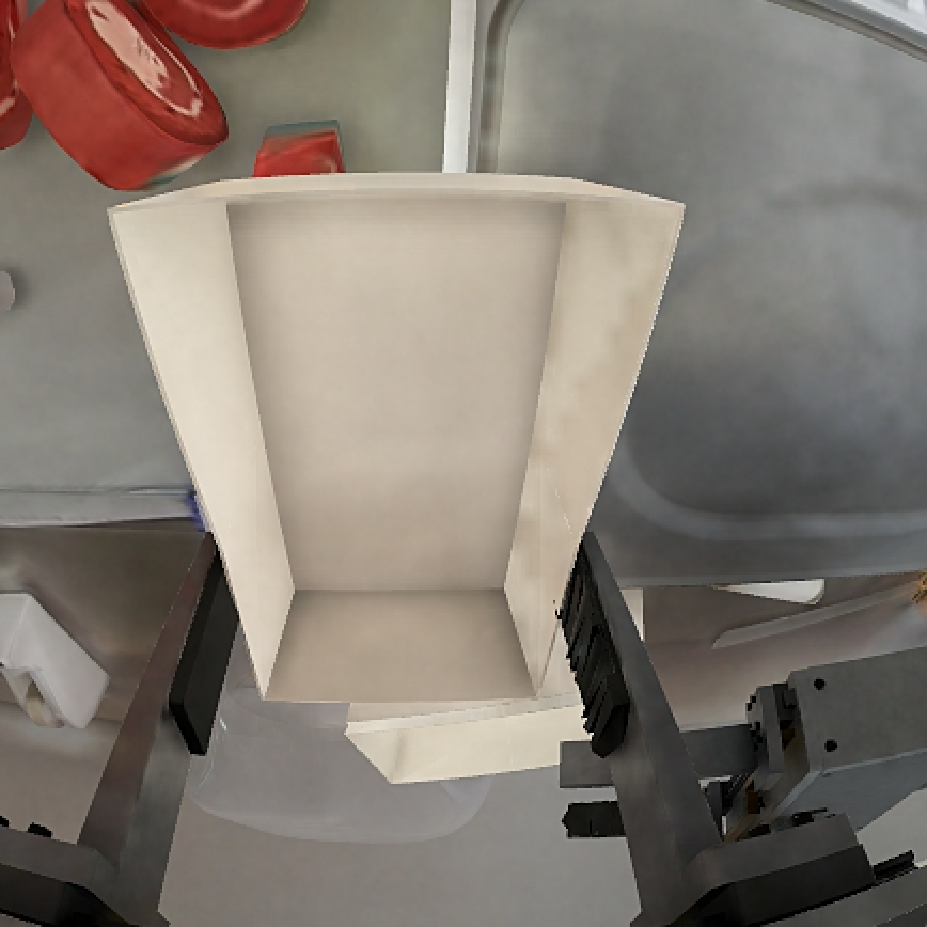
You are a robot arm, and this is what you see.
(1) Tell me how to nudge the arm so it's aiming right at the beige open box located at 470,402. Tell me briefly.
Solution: About 1.7 cm to the right and 3.3 cm up.
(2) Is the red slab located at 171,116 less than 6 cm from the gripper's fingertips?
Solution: No.
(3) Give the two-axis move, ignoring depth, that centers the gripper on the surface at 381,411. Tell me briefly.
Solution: Translate 0.4 cm to the left and 3.0 cm up.
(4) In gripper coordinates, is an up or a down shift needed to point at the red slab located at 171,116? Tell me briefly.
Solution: It's up.
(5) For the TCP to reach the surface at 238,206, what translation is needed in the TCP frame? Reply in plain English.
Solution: Estimate: 3.1 cm to the left, 8.1 cm up and 1.2 cm forward.
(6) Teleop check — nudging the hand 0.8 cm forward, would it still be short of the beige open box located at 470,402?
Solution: Yes.
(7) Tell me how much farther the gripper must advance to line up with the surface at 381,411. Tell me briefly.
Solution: Approx. 2.1 cm.
